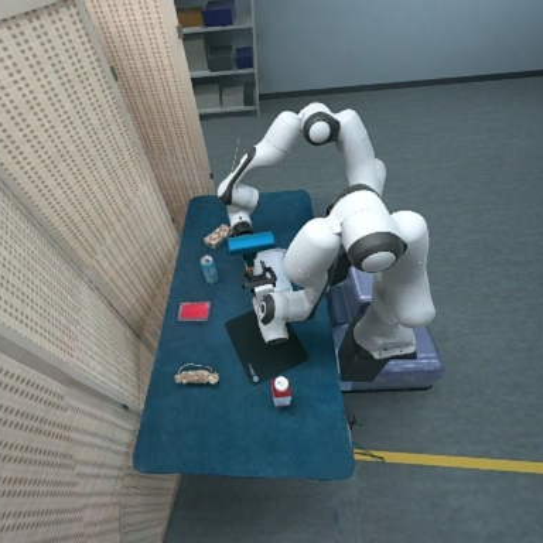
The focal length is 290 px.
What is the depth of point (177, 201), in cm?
184.7
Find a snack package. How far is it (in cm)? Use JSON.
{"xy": [225, 231], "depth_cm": 151.5}
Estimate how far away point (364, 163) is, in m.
1.063
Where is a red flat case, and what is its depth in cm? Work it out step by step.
Position in the image: (188, 314)
Edges: (179, 311), (209, 311)
Apparent size = 209 - 179 = 30 px
Physical size ~ 13.1 cm
Depth = focal length * physical size / apparent size = 290 * 13.1 / 30 = 126.6 cm
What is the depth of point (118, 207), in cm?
115.8
